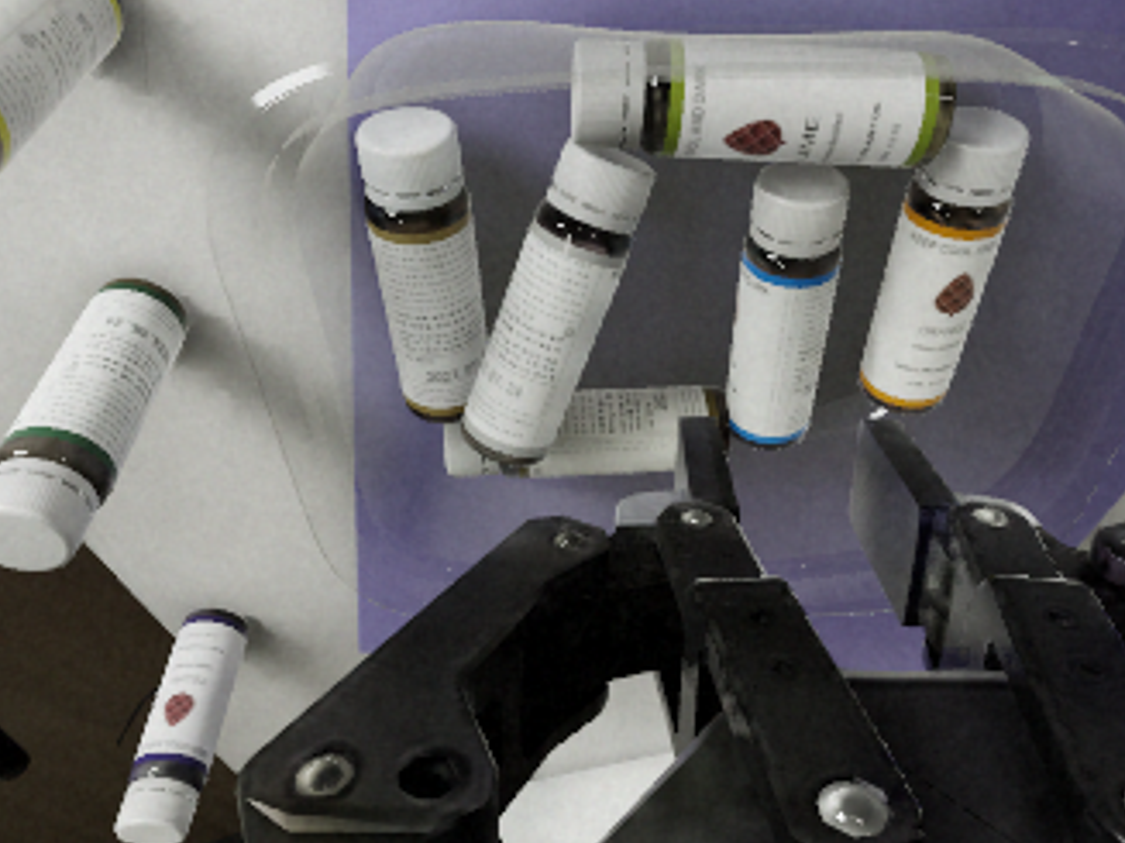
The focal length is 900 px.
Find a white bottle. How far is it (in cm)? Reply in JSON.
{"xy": [796, 345], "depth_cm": 22.4}
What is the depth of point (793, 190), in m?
0.202
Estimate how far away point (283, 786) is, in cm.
8.1
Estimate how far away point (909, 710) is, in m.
0.096
